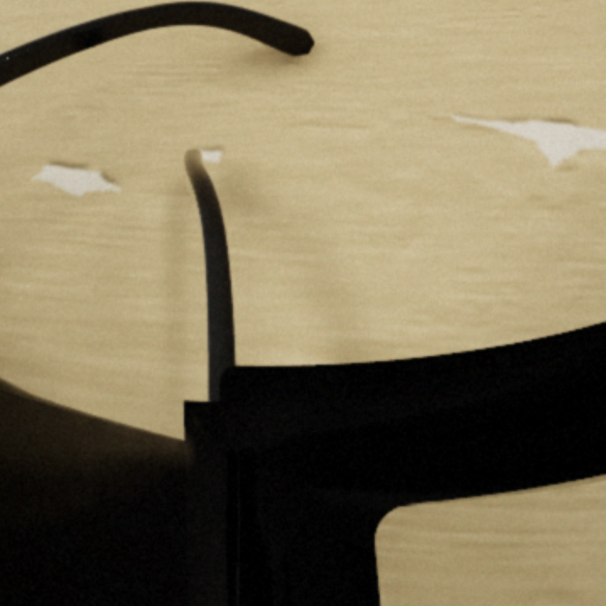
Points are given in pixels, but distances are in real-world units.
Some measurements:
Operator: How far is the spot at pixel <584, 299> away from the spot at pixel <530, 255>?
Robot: 0.015 meters.
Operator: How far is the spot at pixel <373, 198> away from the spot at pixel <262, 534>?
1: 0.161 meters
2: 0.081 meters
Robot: 2
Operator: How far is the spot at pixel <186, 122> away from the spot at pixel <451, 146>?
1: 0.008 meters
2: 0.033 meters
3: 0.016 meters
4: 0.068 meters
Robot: 4
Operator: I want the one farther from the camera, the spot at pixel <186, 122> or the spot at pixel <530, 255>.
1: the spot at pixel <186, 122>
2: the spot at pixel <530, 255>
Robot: 1
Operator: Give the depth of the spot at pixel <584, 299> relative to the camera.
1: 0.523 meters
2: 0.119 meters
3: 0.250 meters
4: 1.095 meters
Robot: 2
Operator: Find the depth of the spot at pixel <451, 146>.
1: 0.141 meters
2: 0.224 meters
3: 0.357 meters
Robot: 1
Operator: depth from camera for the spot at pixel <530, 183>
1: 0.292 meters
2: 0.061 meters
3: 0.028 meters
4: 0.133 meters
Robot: 4
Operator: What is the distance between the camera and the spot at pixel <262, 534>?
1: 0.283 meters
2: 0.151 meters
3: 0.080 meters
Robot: 3
